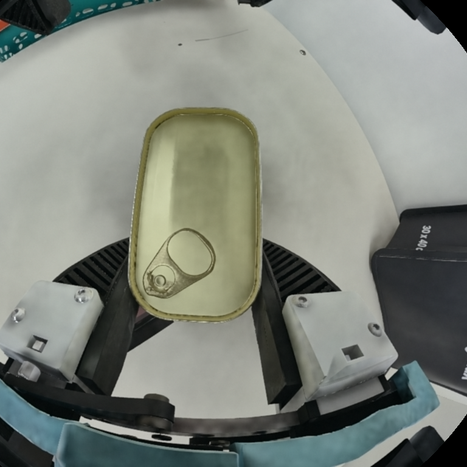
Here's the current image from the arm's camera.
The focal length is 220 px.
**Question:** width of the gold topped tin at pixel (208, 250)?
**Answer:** Approximately 0.057 m.

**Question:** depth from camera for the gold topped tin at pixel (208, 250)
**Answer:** 0.089 m or so.

